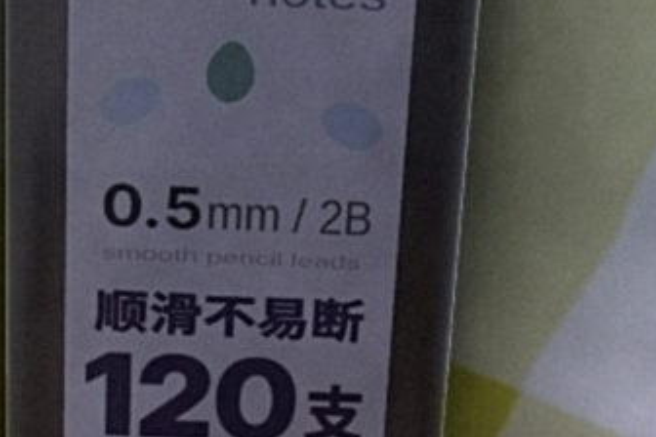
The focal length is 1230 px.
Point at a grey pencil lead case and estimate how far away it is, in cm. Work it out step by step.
Position in the image: (180, 375)
Endpoints: (6, 129), (468, 139)
Size in the image = √((468 − 6)² + (139 − 129)²) = 462 px
Real size ≈ 2.9 cm
Distance from the camera = focal length × real size ÷ size in the image = 1230 × 2.9 ÷ 462 = 7.7 cm
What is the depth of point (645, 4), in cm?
8.8
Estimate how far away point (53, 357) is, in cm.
8.1
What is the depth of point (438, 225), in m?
0.08
